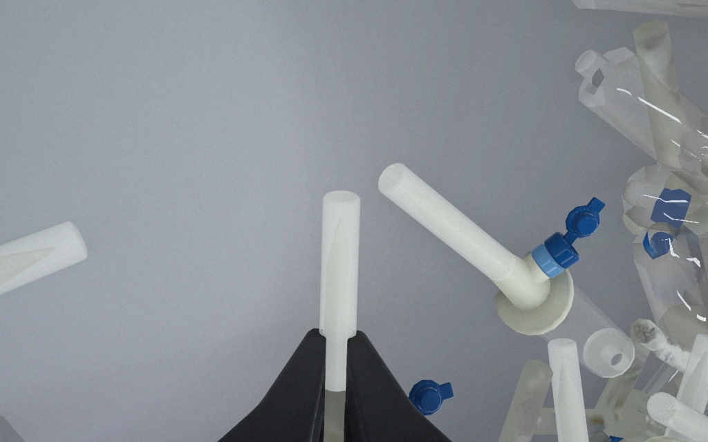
> Would you say the surface at (527,295) is behind the surface at (643,355), depth-wise, from the camera's view? Yes or no?
no
> In this picture, how far from the camera is the drip chamber at (544,286) (meters)? Number only.
0.130
> Let me know the depth of the surface at (517,278). [meters] Number only.
0.126
> Looking at this photo, what's the depth of the surface at (516,300) (meters)? Number only.
0.130
> Please estimate how far the drip chamber at (544,286) lies from the surface at (308,416). [meters] Number only.
0.071
> From where the camera is, is the surface at (545,307) the more distant one compared to the surface at (308,416)? Yes or no?
yes
> Distance of the surface at (422,398) from the lens (meters)? Number only.
0.117
